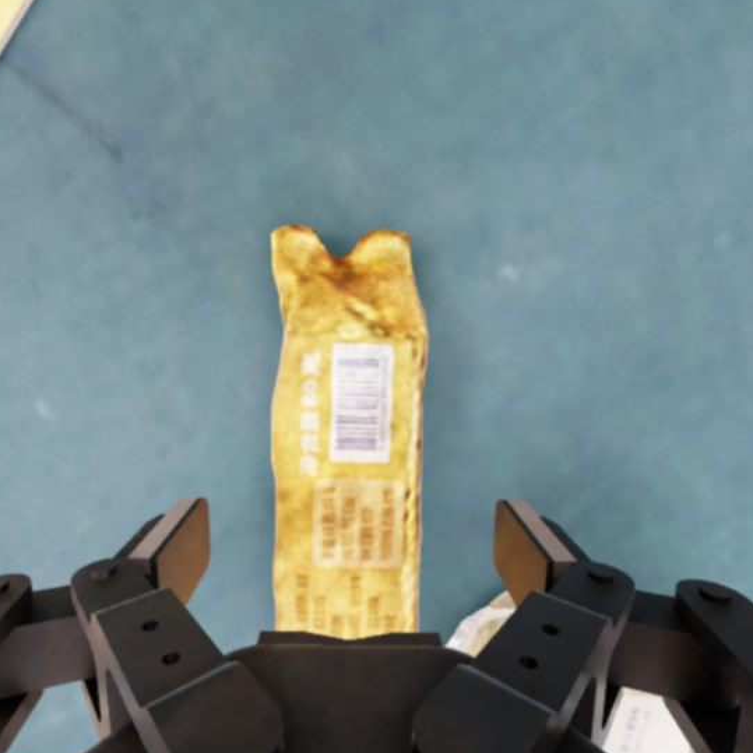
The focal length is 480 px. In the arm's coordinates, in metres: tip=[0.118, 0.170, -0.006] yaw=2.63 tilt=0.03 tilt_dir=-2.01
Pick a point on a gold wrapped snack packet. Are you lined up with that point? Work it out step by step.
Gold wrapped snack packet: pixel (319, 425)
Going straight down, the gripper lands at: (351, 508)
Gap right in the picture ≈ -0.010 m
Gap up in the picture ≈ 0.029 m
Picture right, in the arm's axes = (cos(yaw), sin(yaw)) = (cos(2.63), sin(2.63)) = (-0.872, 0.490)
Picture up, in the arm's axes = (-sin(yaw), cos(yaw)) = (-0.490, -0.872)
Move = gap right · picture right + gap up · picture up = -0.010 · (-0.872, 0.490) + 0.029 · (-0.490, -0.872) = (-0.005, -0.030) m
Target = tip + move = (0.118, 0.170) + (-0.005, -0.030) = (0.113, 0.140) m
Length of the move = √((-0.005)² + (-0.030)²) = 0.030 m
Lined up (within 0.02 m)? 0.030 ≥ 0.02, so no
